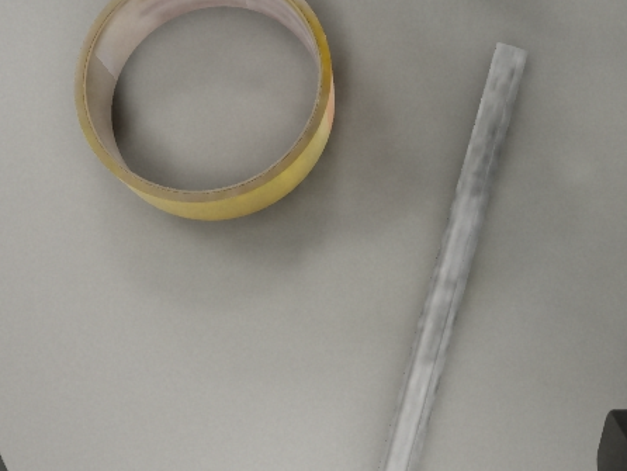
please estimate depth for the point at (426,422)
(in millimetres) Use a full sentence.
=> From where the picture was taken, the point at (426,422) is about 289 millimeters away.
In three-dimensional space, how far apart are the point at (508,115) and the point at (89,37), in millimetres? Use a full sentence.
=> As the crow flies, the point at (508,115) to the point at (89,37) is 151 millimeters.
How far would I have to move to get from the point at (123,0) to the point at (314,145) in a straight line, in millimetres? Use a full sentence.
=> The direct distance between the point at (123,0) and the point at (314,145) works out to 84 millimeters.
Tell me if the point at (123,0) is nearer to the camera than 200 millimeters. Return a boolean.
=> False
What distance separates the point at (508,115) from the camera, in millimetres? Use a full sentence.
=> The point at (508,115) is at a depth of 306 millimeters.
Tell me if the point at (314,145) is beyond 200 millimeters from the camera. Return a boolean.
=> True
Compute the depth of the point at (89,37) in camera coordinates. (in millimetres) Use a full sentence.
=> The estimated depth of the point at (89,37) from the camera is 292 millimeters.
